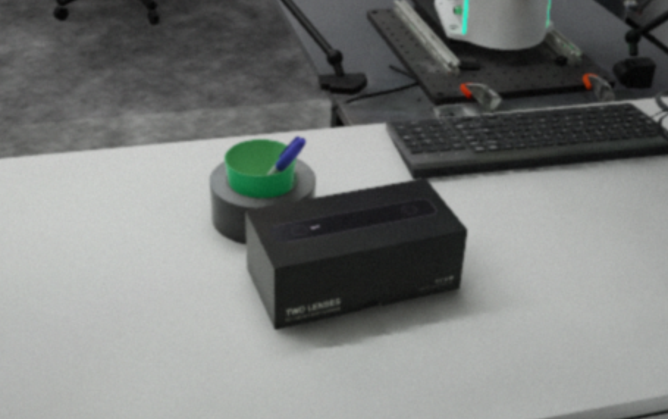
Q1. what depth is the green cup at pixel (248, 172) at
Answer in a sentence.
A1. The green cup at pixel (248, 172) has a depth from the camera of 1.032m.

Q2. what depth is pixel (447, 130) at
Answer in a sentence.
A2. Pixel (447, 130) has a depth from the camera of 1.182m.

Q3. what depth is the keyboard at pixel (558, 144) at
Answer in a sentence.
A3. The keyboard at pixel (558, 144) has a depth from the camera of 1.148m.

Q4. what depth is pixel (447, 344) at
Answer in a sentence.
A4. Pixel (447, 344) has a depth from the camera of 0.866m.

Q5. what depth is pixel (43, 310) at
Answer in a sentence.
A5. Pixel (43, 310) has a depth from the camera of 0.891m.

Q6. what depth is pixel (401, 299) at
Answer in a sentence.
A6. Pixel (401, 299) has a depth from the camera of 0.913m.

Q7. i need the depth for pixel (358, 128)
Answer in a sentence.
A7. Looking through the camera, pixel (358, 128) is about 1.208m away.

